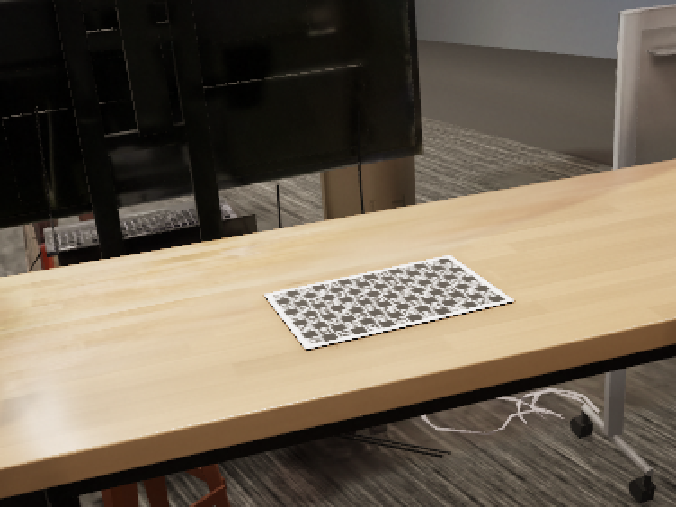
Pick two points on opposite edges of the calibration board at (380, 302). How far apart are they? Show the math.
Real size ≈ 29.8 cm
Endpoints: (284, 323), (485, 280)
Size in the image = √((485 - 284)² + (323 - 280)²) = 206 px
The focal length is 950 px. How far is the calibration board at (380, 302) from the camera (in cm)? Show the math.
Distance from the camera = focal length × real size / size in the image = 950 × 29.8 / 206 = 137.4 cm
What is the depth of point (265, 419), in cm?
108.2
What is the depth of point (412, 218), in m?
1.65
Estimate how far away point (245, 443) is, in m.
1.13
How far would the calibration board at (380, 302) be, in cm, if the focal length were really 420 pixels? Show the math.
Distance from the camera = focal length × real size / size in the image = 420 × 29.8 / 206 = 60.8 cm
